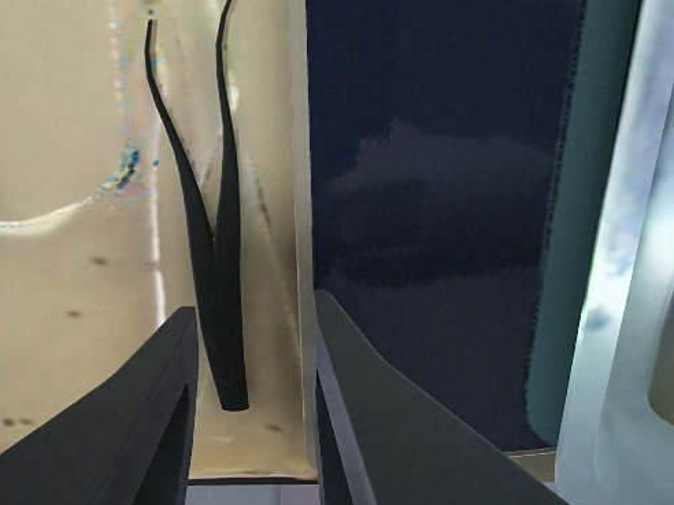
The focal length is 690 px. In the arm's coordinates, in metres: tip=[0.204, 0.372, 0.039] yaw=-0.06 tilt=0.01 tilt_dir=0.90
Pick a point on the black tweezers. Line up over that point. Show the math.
Black tweezers: pixel (221, 320)
Where the gripper would land: (259, 221)
Gap right in the picture ≈ -0.009 m
Gap up in the picture ≈ -0.028 m
Picture right, in the arm's axes = (cos(yaw), sin(yaw)) = (cos(-0.06), sin(-0.06)) = (0.998, -0.060)
Picture up, in the arm's axes = (-sin(yaw), cos(yaw)) = (0.060, 0.998)
Move = gap right × picture right + gap up × picture up = -0.009 × (0.998, -0.060) + (-0.028) × (0.060, 0.998) = (-0.011, -0.027) m
Goal = tip + move = (0.204, 0.372) + (-0.011, -0.027) = (0.193, 0.345) m
Distance to move = √((-0.011)² + (-0.027)²) = 0.029 m
Already lined up (within 0.02 m)? 0.029 ≥ 0.02, so no
